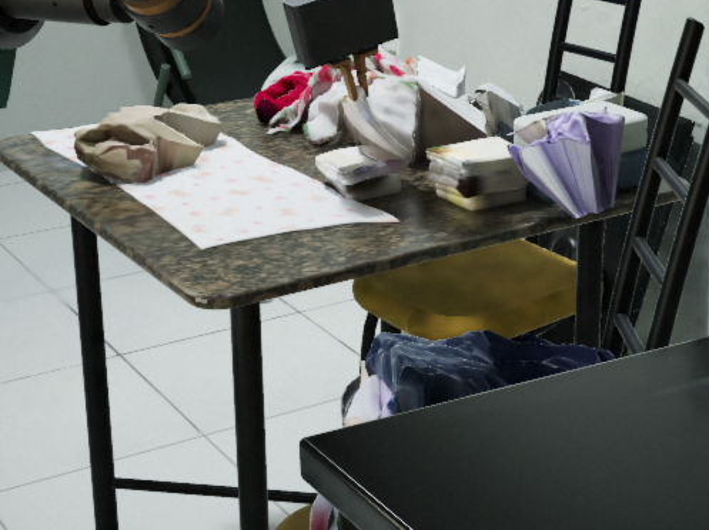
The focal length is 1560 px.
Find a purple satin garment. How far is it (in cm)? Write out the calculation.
Position in the image: (565, 146)
Edges: (563, 112), (575, 217)
Span in the image = sqrt((575 - 563)**2 + (217 - 112)**2) = 106 px
True span ~ 14.2 cm
Distance = focal length * true span / span in the image = 1560 * 14.2 / 106 = 209.0 cm
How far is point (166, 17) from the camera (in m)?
1.686
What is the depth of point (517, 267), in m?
2.620
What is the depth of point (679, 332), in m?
3.160
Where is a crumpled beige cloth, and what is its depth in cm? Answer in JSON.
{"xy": [180, 141], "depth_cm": 222.8}
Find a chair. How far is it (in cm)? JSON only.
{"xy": [698, 201], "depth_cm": 157.8}
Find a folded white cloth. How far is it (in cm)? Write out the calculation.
Position in the image: (478, 187)
Edges: (428, 177), (523, 185)
Span in the image = sqrt((523 - 428)**2 + (185 - 177)**2) = 95 px
True span ~ 13.1 cm
Distance = focal length * true span / span in the image = 1560 * 13.1 / 95 = 215.1 cm
